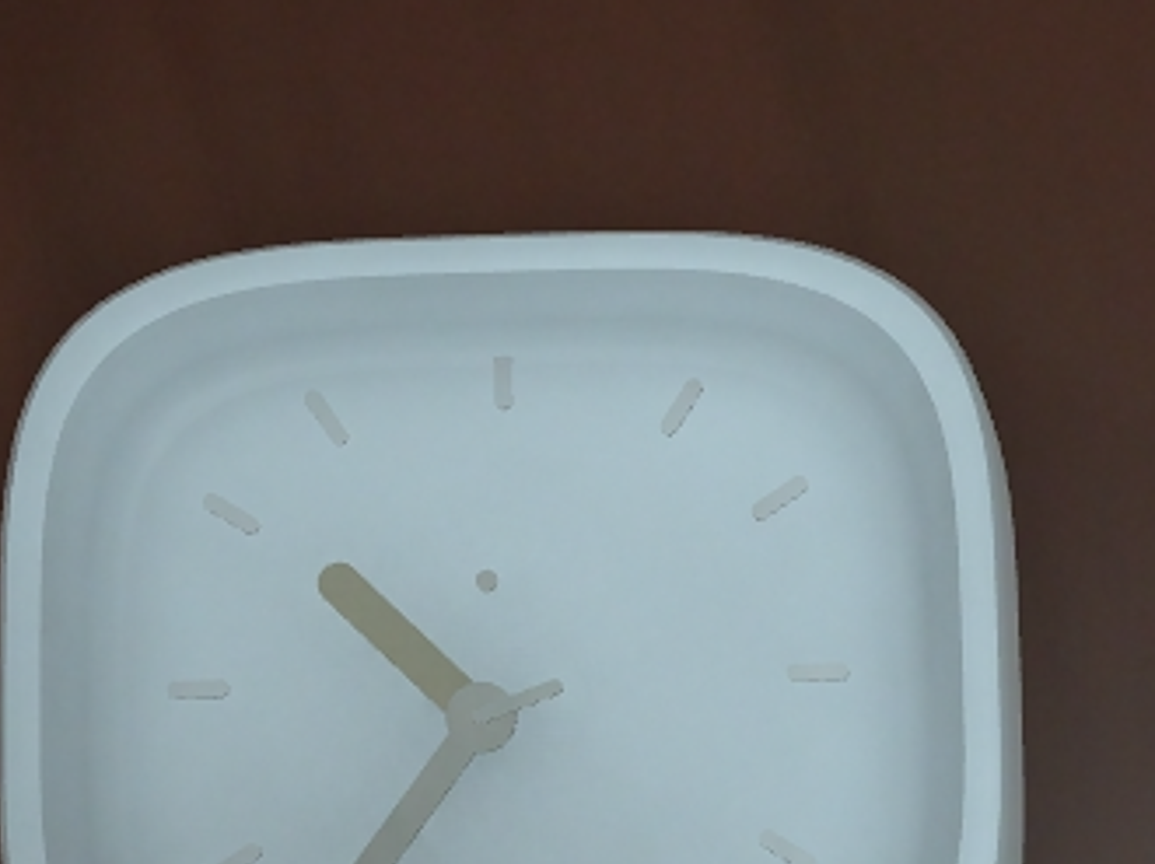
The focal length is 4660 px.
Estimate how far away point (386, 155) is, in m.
0.462
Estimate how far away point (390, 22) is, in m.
0.464
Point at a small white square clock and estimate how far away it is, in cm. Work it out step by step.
Position in the image: (722, 820)
Endpoints: (0, 725), (1021, 699)
Size in the image = √((1021 − 0)² + (725 − 699)²) = 1021 px
Real size ≈ 9.0 cm
Distance = focal length × real size / size in the image = 4660 × 9.0 / 1021 = 41.1 cm
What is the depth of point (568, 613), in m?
0.421
